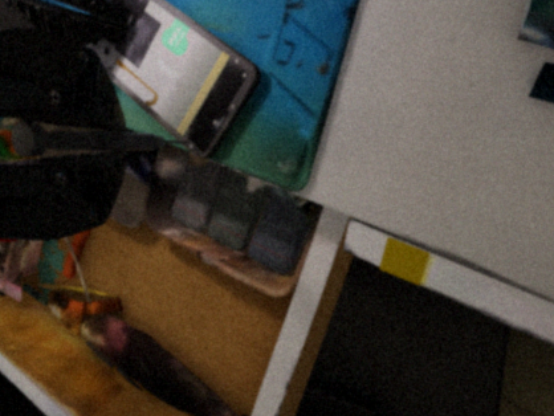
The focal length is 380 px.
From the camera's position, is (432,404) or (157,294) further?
(432,404)

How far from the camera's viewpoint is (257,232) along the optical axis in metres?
0.324

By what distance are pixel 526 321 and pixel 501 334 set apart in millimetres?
480

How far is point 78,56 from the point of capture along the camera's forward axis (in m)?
0.130

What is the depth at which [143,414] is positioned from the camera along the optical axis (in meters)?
0.352

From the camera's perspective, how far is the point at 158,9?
25.8 cm

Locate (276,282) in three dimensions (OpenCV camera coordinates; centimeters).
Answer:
(-0.2, 6.1, 31.7)

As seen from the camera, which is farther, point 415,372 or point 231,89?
point 415,372

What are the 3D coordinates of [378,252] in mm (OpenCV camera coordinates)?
(54, 24, 213)

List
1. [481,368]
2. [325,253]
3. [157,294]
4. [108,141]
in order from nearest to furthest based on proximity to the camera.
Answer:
[108,141]
[325,253]
[157,294]
[481,368]

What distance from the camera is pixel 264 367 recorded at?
34.4cm

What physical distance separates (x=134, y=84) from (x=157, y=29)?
1.61 inches

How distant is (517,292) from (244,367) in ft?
0.797

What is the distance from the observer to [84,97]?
5.27 inches

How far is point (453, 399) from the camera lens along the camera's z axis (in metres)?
0.622

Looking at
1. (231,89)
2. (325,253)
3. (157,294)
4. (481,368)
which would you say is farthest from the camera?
(481,368)

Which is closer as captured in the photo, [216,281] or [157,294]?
[216,281]

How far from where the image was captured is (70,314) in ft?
1.375

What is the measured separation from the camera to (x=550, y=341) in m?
0.183

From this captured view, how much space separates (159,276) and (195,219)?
0.284 feet

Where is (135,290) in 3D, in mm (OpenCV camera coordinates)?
(-154, 89, 406)

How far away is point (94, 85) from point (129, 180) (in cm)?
27.6
